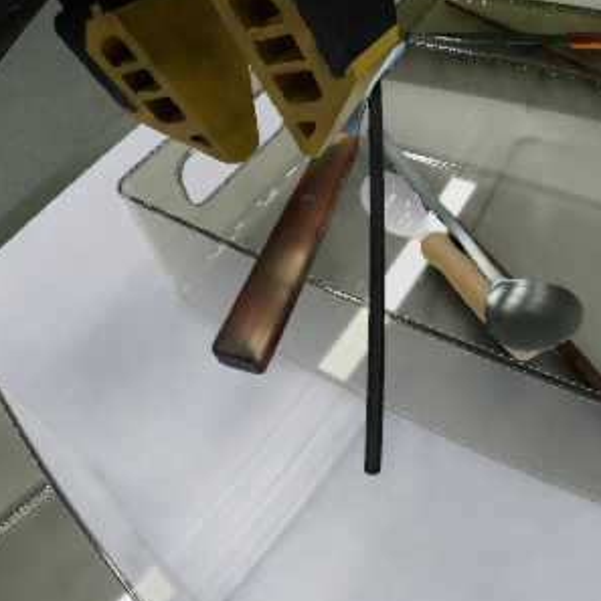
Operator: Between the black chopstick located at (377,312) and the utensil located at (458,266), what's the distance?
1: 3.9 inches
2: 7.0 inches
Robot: 1: 3.9 inches
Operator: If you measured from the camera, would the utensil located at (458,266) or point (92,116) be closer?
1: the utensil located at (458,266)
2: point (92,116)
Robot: 1: the utensil located at (458,266)
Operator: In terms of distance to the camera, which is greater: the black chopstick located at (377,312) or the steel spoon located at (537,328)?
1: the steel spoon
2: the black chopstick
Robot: 1: the steel spoon
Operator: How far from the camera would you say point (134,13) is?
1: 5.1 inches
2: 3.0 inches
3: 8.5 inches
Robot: 1: 5.1 inches
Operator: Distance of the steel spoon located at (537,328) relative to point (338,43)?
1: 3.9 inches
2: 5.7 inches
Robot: 2: 5.7 inches
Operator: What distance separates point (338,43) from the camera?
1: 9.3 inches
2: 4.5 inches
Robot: 2: 4.5 inches
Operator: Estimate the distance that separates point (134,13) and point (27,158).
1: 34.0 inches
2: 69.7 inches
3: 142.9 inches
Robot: 2: 69.7 inches
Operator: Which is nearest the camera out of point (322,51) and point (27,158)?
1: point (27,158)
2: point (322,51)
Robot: 2: point (322,51)
